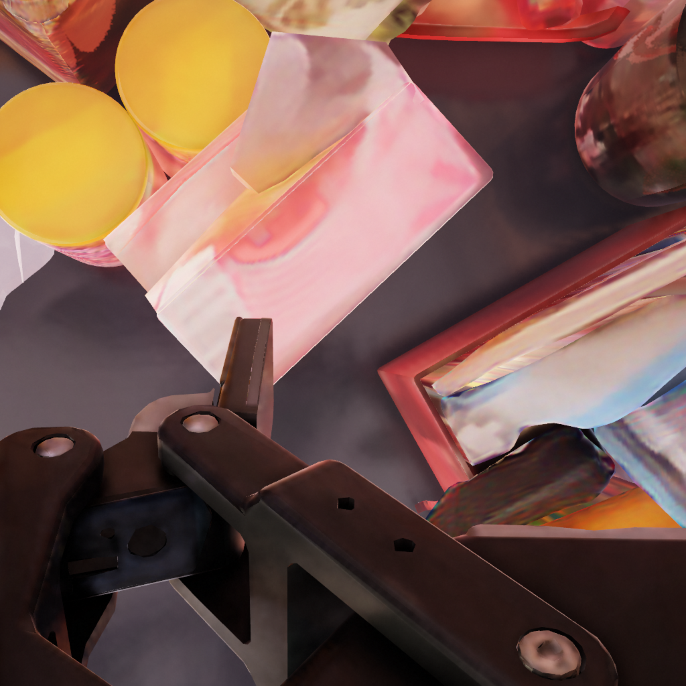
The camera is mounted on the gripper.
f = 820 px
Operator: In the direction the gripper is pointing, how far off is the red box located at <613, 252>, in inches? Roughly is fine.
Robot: 8 inches
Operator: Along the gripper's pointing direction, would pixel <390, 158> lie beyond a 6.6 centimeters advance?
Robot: Yes
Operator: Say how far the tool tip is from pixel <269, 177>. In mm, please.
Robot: 110 millimeters
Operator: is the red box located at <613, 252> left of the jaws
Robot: No
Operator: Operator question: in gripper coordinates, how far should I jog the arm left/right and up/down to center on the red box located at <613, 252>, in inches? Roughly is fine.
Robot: Right 4 inches; down 2 inches
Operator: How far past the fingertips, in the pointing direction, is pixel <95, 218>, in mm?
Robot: 168 millimeters
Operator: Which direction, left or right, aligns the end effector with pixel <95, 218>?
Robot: Left
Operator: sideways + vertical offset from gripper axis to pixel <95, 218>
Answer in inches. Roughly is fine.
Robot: Left 5 inches; down 1 inch
